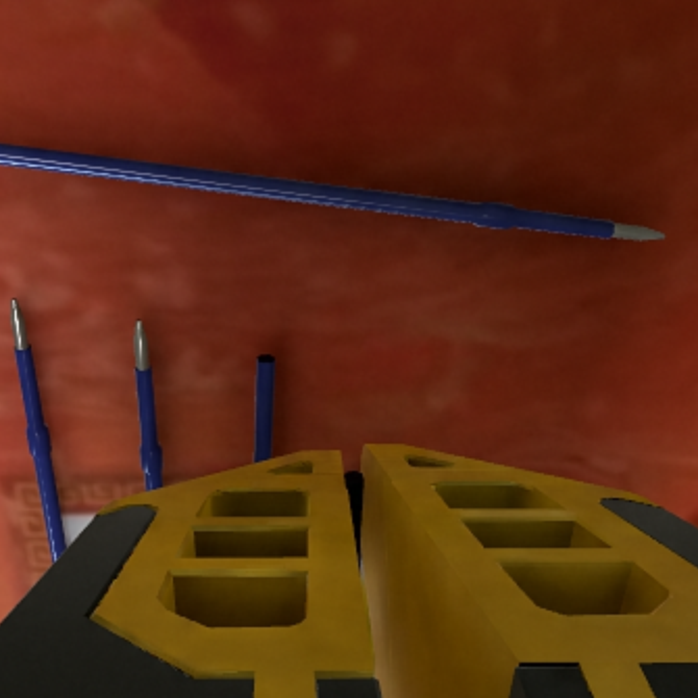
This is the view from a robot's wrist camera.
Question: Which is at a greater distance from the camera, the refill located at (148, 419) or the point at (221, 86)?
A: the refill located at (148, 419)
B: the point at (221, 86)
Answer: A

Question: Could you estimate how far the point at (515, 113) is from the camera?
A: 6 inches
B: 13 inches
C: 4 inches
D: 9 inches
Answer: C

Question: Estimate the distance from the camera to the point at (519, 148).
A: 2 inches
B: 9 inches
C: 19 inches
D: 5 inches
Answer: D

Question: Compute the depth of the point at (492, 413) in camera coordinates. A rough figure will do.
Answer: 5 inches

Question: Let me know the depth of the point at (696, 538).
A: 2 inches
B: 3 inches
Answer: B

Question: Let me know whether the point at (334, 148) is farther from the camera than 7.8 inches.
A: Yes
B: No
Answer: B

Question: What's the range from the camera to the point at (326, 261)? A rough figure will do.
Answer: 5 inches

